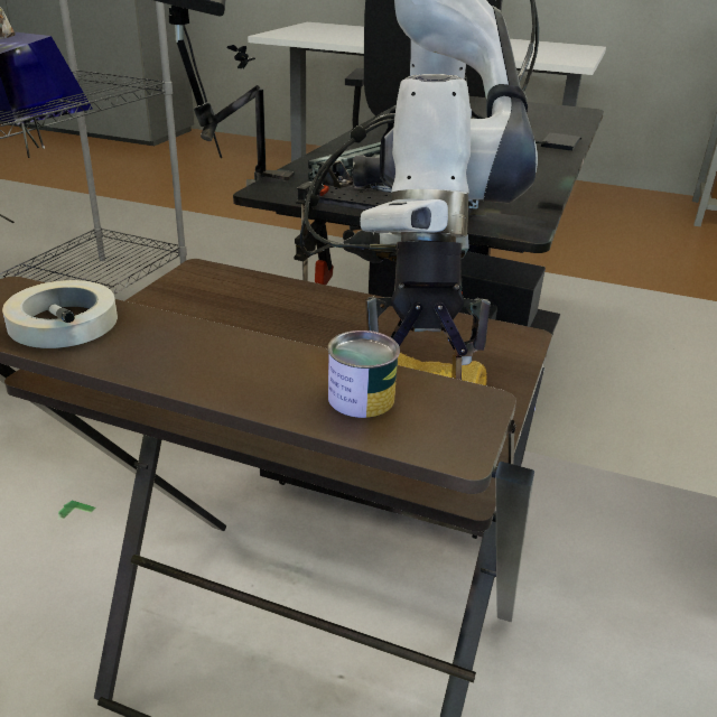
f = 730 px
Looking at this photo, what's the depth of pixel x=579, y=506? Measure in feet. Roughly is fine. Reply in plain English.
Pixel x=579, y=506 sits about 6 feet away.
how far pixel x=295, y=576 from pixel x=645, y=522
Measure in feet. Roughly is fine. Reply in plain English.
Roughly 3 feet.
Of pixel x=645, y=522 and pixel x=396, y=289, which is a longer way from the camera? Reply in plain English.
Looks like pixel x=645, y=522.
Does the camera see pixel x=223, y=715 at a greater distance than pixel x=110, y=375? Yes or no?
yes
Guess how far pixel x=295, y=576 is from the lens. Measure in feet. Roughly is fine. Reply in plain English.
Close to 5 feet.
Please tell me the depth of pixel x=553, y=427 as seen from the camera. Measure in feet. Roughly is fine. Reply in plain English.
Estimated at 7 feet.
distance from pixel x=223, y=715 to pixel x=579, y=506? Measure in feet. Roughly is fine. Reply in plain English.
Straight line: 3 feet.
